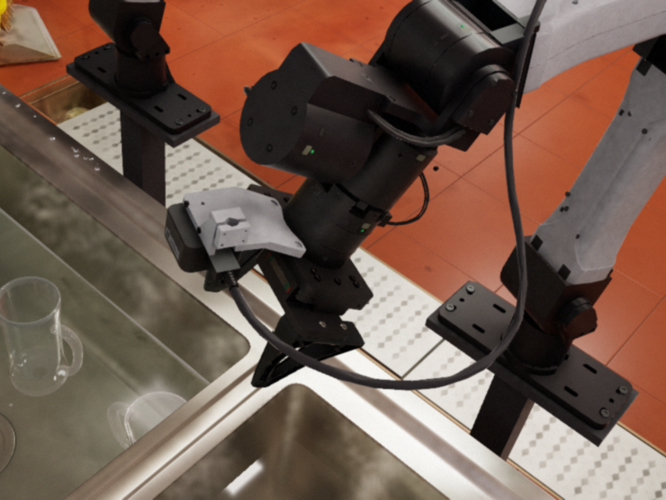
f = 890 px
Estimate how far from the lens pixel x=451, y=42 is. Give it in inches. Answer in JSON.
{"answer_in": 20.6}
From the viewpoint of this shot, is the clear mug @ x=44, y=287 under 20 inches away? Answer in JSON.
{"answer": false}
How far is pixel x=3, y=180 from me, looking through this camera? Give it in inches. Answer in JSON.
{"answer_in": 43.4}
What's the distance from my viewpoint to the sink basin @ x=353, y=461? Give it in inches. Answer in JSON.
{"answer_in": 34.4}
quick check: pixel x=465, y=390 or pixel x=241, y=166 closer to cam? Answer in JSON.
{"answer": "pixel x=465, y=390"}
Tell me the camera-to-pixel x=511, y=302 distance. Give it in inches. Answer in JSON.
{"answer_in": 83.7}
